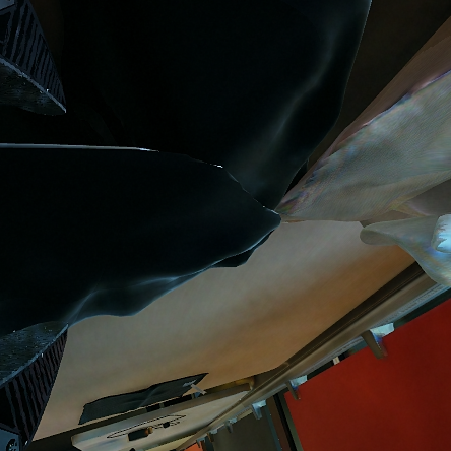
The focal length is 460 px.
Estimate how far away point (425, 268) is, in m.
0.316
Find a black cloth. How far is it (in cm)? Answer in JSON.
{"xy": [119, 406], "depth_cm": 126.1}
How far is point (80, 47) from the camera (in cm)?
22.2
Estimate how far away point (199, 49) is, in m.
0.192
